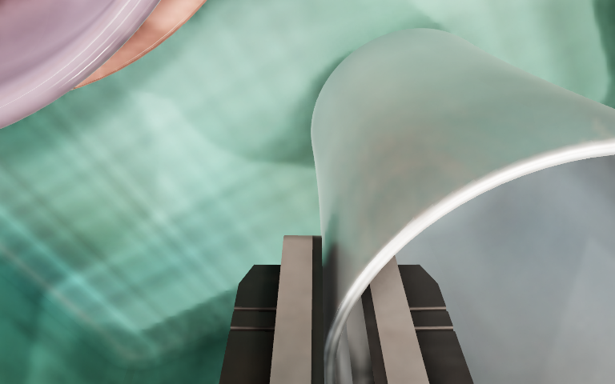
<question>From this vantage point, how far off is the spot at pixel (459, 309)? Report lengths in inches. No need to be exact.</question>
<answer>5 in</answer>
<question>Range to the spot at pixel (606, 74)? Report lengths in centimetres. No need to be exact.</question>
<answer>17 cm</answer>
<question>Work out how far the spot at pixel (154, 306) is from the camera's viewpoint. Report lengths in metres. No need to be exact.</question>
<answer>0.22 m</answer>
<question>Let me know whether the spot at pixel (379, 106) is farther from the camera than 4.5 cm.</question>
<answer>yes</answer>
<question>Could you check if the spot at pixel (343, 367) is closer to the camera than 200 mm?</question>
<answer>yes</answer>
